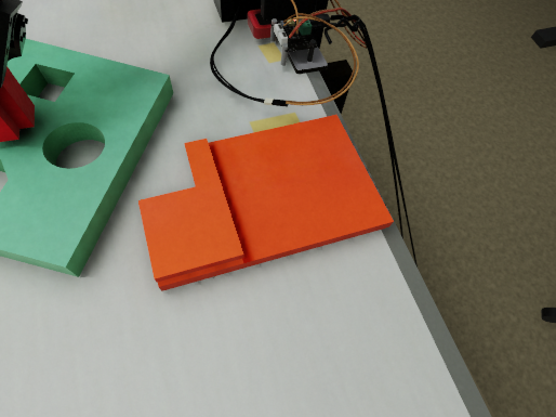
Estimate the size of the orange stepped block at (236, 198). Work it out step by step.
Actual span ≈ 17.2 cm
Edge pixels: (142, 225), (363, 163)
Span in the image = √((363 - 142)² + (225 - 163)²) = 230 px
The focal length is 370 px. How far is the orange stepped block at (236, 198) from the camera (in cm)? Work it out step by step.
Depth = focal length · actual span / span in the image = 370 · 17.2 / 230 = 27.7 cm
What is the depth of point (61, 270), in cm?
24.3
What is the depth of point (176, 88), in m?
0.332
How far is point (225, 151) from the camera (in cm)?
29.3
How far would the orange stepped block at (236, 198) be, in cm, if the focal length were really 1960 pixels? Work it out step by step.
Depth = focal length · actual span / span in the image = 1960 · 17.2 / 230 = 146.6 cm
